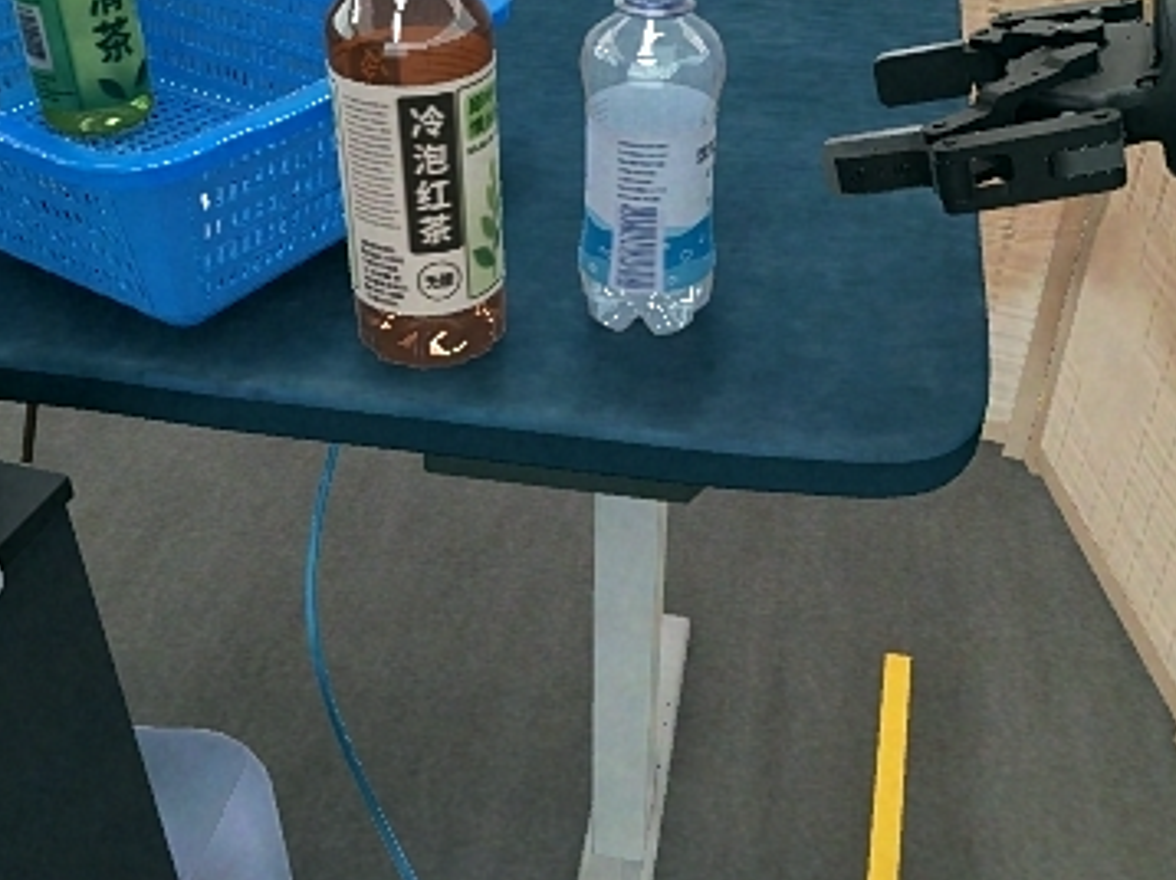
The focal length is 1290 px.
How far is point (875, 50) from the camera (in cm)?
87.7
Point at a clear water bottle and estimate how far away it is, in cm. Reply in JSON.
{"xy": [658, 44], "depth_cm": 51.2}
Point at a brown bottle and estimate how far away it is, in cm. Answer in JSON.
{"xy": [435, 185], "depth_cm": 51.0}
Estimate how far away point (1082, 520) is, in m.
1.611
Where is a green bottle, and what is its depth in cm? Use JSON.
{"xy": [90, 34], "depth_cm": 71.5}
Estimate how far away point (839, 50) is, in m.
0.878
